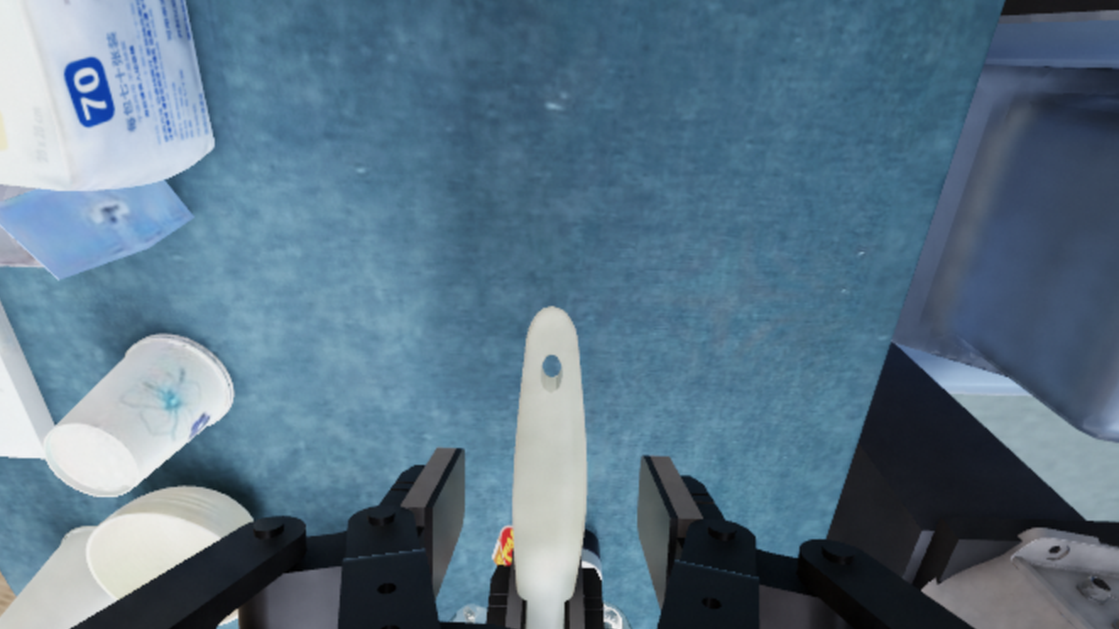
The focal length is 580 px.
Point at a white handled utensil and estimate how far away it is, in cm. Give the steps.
Location: (536, 475)
Endpoints: (514, 465), (586, 477)
Span in the image = sqrt((586 - 514)^2 + (477 - 465)^2) = 73 px
Physical span: about 2.2 cm
Depth = focal length * physical span / span in the image = 580 * 2.2 / 73 = 17.5 cm
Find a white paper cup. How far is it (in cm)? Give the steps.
Location: (132, 415)
Endpoints: (99, 382), (171, 454)
Span in the image = sqrt((171 - 99)^2 + (454 - 382)^2) = 102 px
Physical span: about 6.1 cm
Depth = focal length * physical span / span in the image = 580 * 6.1 / 102 = 34.7 cm
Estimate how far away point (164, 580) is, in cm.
8.7
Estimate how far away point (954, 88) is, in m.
0.311
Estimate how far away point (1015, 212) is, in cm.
44.6
